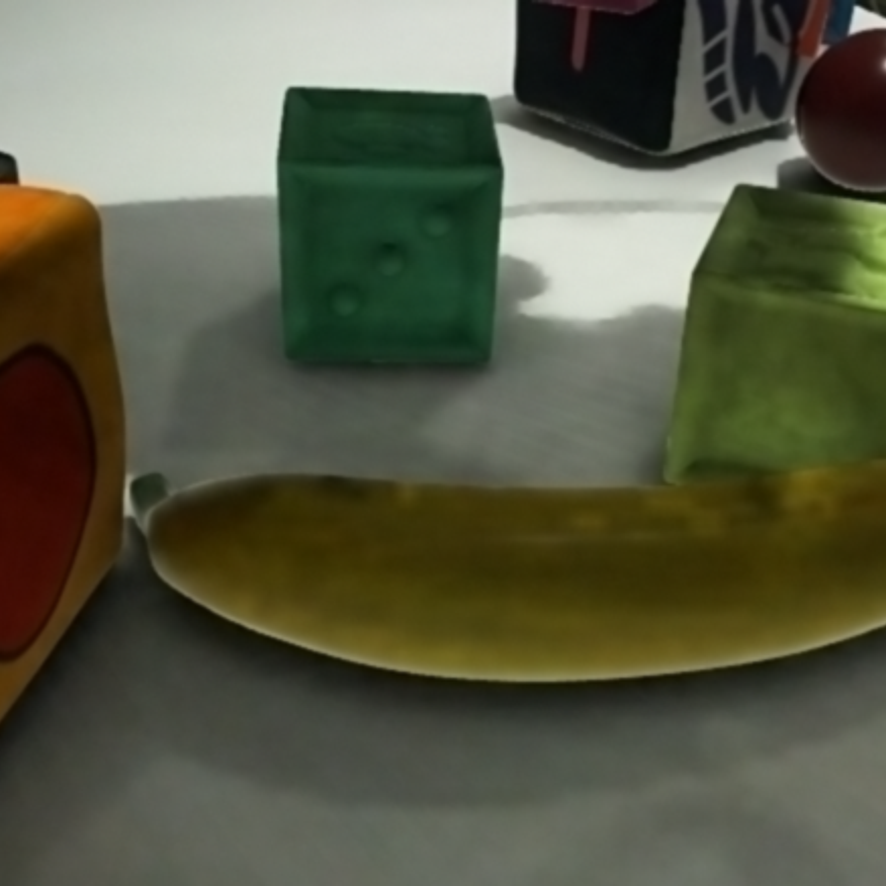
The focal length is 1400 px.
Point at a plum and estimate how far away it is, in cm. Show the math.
Location: (878, 81)
Edge pixels: (874, 28), (874, 189)
Apparent size = 189 − 28 = 161 px
Actual size ≈ 5.1 cm
Depth = focal length × actual size / apparent size = 1400 × 5.1 / 161 = 44.3 cm
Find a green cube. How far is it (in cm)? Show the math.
Location: (417, 274)
Edge pixels: (385, 361), (392, 91)
Apparent size = √((392 − 385)² + (361 − 91)²) = 270 px
Actual size ≈ 7.4 cm
Depth = focal length × actual size / apparent size = 1400 × 7.4 / 270 = 38.4 cm
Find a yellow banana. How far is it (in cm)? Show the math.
Location: (468, 617)
Edge pixels: (573, 487), (576, 679)
Apparent size = √((576 − 573)² + (679 − 487)²) = 192 px
Actual size ≈ 3.5 cm
Depth = focal length × actual size / apparent size = 1400 × 3.5 / 192 = 25.5 cm
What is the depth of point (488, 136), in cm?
35.0
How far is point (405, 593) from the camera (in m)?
0.243
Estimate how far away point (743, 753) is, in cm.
25.3
